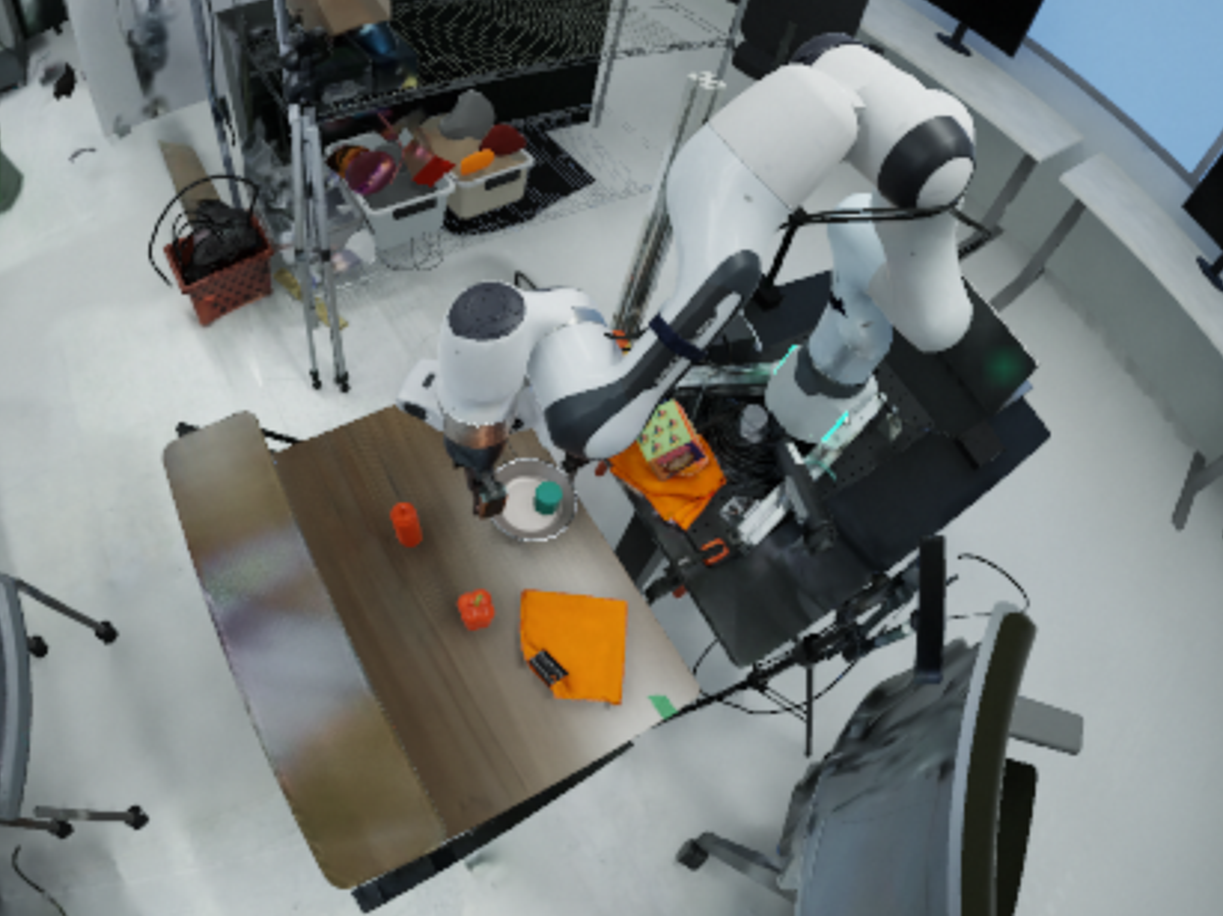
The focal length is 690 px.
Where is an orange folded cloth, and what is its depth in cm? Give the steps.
Pixel: (554, 626)
Endpoints: (521, 641), (624, 651)
Span in pixels = sqrt((624 - 521)^2 + (651 - 641)^2) = 103 px
True span ≈ 14.3 cm
Depth = focal length * true span / span in pixels = 690 * 14.3 / 103 = 95.8 cm
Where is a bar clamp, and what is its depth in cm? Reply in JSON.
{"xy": [653, 596], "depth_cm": 103.9}
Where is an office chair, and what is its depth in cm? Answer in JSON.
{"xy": [873, 860], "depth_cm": 74.7}
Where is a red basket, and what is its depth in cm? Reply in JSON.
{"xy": [200, 260], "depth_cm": 179.8}
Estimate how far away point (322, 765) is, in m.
0.68
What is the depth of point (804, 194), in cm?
53.2
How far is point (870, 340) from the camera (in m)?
0.89
